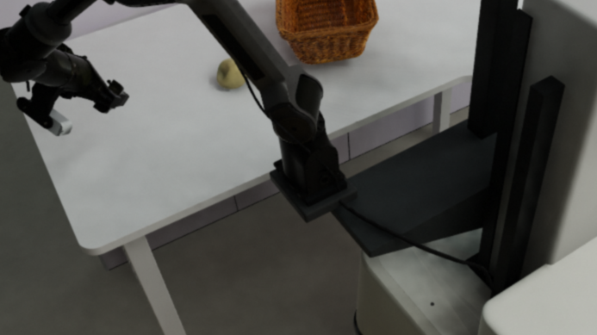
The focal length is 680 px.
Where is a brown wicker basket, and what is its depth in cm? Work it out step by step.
Location: (341, 24)
Edge pixels: (275, 13), (374, 0)
Size in the image = sqrt((374 - 275)^2 + (13 - 0)^2) = 100 px
Actual size: about 19.3 cm
Distance = focal length * actual size / size in the image = 680 * 19.3 / 100 = 131.2 cm
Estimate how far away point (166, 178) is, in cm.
116.0
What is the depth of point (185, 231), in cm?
201.8
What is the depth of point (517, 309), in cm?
99.1
